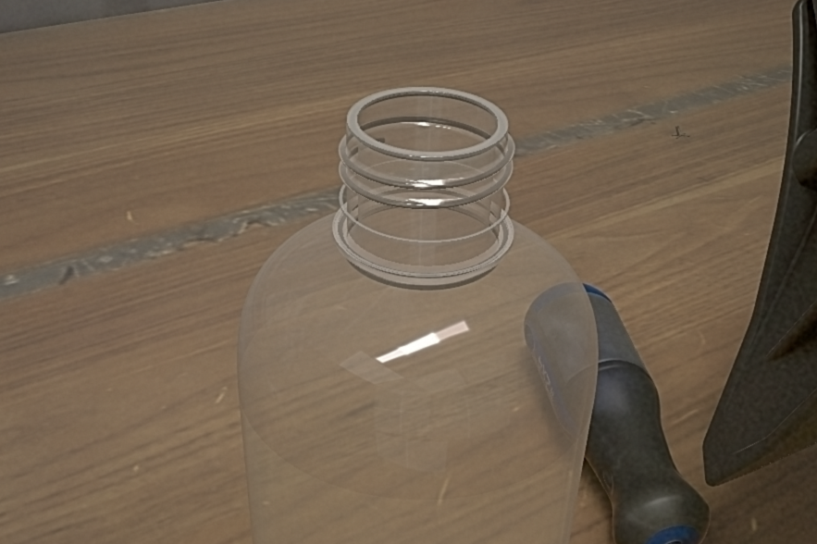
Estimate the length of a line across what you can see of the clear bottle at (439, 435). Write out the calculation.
Actual size ~ 5.6 cm
Edges: (242, 435), (587, 435)
Size in the image = 587 - 242 = 345 px
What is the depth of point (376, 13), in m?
0.682
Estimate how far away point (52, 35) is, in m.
0.628
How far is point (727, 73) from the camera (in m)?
0.623
